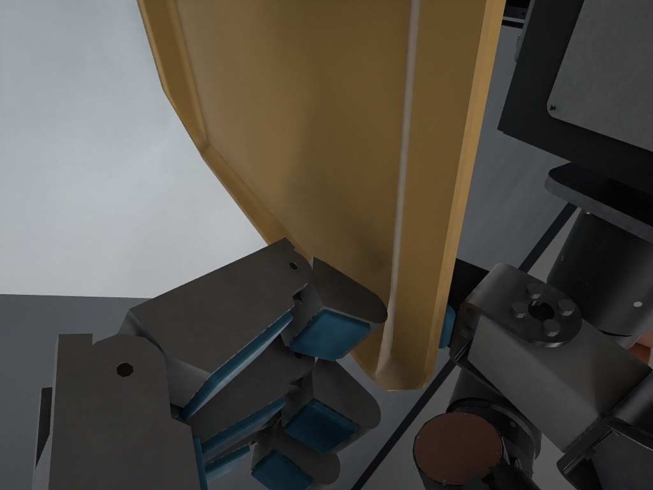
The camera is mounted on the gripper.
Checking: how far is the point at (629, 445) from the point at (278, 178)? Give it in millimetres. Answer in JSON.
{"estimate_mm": 227}
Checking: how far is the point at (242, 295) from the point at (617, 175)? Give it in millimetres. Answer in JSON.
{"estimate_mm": 425}
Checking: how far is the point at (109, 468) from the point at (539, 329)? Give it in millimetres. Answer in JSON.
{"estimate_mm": 96}
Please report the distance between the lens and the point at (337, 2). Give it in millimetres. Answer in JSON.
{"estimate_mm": 141}
